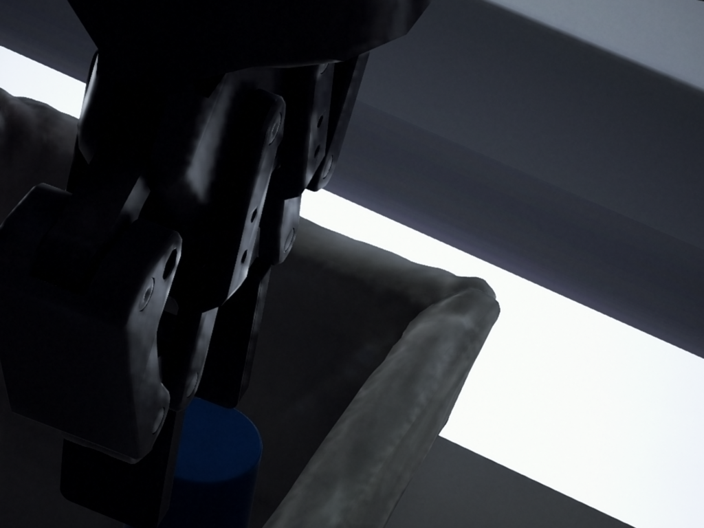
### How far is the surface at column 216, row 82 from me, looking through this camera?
Depth: 18.3 inches.

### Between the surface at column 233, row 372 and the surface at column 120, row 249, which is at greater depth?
Farther: the surface at column 233, row 372

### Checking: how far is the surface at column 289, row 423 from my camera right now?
It's about 26.9 inches away.

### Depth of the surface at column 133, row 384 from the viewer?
I'd estimate 18.6 inches.

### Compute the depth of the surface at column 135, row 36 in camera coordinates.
Close to 17.9 inches.

